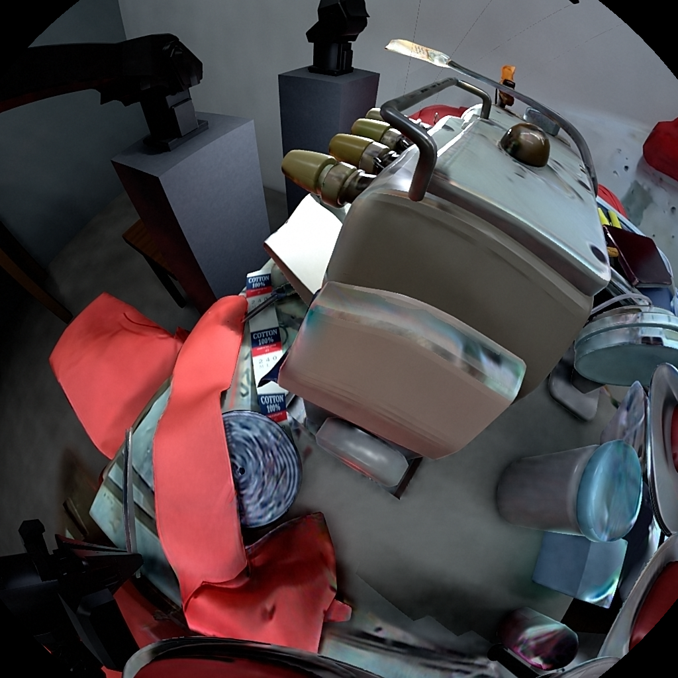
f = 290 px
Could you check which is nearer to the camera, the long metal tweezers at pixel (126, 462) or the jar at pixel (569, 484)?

The jar.

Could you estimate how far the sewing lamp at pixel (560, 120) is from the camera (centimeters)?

About 12.2 cm.

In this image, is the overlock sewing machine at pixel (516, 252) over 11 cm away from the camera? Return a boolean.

False

